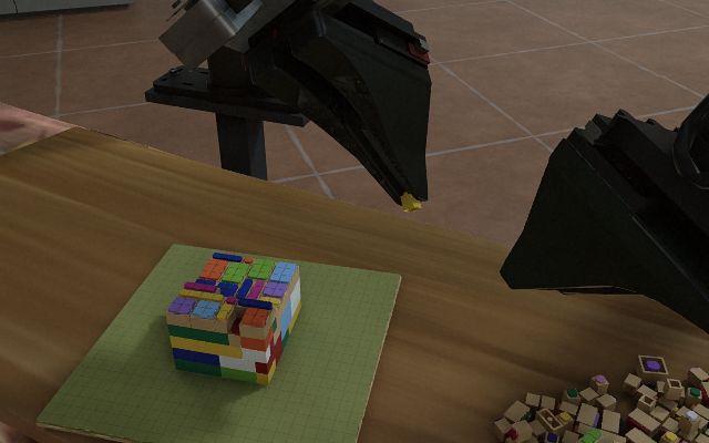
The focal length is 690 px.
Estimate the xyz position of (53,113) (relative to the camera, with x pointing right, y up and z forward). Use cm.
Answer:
(-86.9, 31.2, 199.7)

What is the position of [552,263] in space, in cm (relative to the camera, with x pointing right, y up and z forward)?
(8.9, -1.9, 31.2)

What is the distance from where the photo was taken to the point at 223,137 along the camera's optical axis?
2.803ft

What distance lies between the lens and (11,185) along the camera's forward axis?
2.186 feet

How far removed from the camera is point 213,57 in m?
0.789

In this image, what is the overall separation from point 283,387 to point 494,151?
4.640 ft

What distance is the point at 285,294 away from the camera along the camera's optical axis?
1.508ft

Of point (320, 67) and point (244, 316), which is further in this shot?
point (244, 316)

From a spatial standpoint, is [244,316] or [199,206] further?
[199,206]

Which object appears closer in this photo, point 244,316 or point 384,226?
point 244,316

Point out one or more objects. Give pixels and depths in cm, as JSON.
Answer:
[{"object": "tan brick", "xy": [691, 420], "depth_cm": 39.9}, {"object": "beige toy brick", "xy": [592, 420], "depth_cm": 41.3}]

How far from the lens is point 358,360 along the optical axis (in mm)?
461

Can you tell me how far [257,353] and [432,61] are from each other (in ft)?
6.632

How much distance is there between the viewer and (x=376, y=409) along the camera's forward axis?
431 millimetres

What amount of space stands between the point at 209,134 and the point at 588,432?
1.606 meters

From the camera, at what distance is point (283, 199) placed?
64.5cm

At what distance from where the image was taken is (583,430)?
1.332ft

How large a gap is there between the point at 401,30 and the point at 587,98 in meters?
1.778
